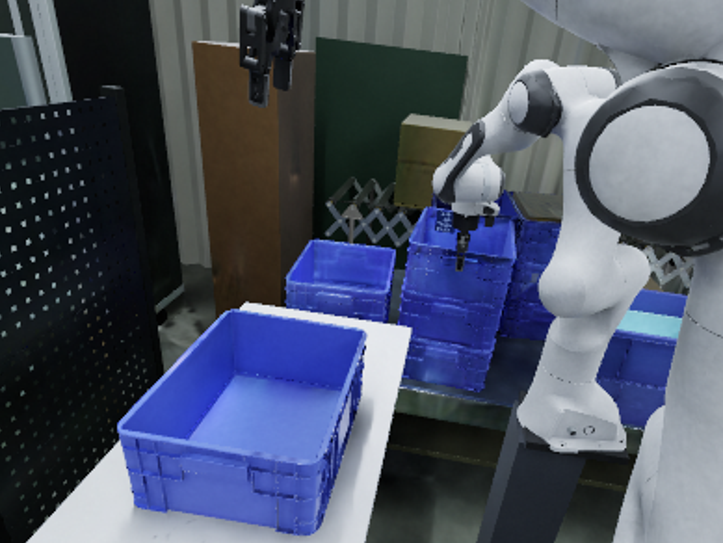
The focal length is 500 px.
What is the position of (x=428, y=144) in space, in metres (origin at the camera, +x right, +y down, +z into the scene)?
(0.329, -0.573, 2.350)

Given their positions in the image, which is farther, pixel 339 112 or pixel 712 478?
pixel 339 112

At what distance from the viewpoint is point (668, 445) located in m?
0.376

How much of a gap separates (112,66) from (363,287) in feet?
4.356

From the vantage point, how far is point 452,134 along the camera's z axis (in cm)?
231.2

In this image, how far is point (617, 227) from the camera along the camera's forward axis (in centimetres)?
31.6

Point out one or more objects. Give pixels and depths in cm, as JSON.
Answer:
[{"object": "crate", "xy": [223, 454], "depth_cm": 73.5}]

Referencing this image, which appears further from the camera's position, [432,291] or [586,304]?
[432,291]

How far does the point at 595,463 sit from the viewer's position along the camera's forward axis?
170.2cm

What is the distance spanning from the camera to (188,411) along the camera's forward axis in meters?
0.967

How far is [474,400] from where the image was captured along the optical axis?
1.491 metres

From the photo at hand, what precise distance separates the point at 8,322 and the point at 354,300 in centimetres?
82.4

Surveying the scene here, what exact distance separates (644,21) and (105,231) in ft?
4.220

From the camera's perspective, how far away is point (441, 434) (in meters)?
1.818

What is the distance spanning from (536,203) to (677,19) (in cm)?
170.7

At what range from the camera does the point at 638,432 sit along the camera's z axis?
1.401 metres

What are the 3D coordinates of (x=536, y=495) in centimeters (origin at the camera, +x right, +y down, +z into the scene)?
(38.2, 48.7, 99.4)

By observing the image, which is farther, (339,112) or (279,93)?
(339,112)
